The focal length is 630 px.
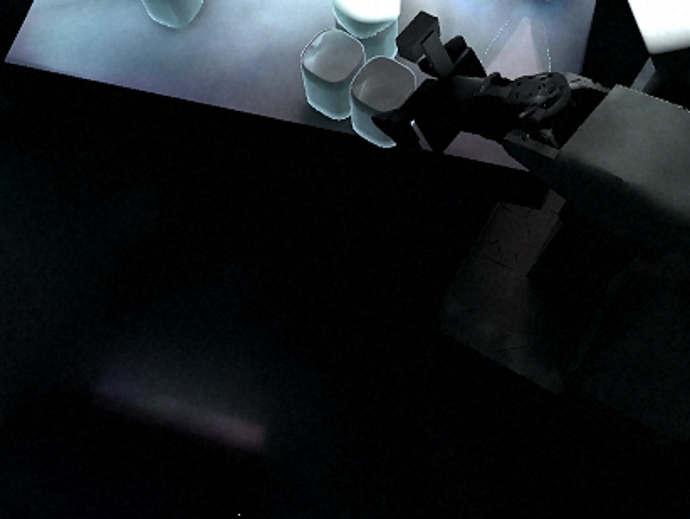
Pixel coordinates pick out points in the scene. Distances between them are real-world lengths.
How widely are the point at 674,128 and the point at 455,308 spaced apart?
78.9 centimetres

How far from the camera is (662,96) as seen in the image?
621mm

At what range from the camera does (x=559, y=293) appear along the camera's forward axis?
128.5cm

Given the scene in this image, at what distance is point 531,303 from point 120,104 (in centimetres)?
85.6

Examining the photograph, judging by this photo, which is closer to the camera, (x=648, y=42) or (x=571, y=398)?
(x=648, y=42)

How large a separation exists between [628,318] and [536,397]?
31.4 centimetres

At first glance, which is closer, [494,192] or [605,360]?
[494,192]

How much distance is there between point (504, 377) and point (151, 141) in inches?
33.73

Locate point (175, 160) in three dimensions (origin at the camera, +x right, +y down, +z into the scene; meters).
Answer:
(-0.357, -0.208, 1.317)

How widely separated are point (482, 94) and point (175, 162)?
85.4 centimetres

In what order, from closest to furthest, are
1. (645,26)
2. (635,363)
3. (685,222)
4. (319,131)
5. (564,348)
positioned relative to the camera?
1. (685,222)
2. (645,26)
3. (319,131)
4. (635,363)
5. (564,348)

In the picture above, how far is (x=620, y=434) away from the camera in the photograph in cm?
122.3

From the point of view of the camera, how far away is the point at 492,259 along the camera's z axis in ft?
4.326

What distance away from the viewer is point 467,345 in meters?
1.266

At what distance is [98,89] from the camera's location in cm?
95.7

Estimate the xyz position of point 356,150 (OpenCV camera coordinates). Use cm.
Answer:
(1.7, -15.8, 91.5)

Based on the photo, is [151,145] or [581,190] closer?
[581,190]

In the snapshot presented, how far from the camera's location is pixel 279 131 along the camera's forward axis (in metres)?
0.926

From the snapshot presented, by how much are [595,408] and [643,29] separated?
810 millimetres

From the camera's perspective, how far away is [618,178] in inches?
20.73

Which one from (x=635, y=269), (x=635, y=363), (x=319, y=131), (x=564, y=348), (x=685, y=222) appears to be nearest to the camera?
(x=685, y=222)

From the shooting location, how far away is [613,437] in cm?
127.9

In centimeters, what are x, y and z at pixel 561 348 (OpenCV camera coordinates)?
(42.6, 17.5, 125.2)
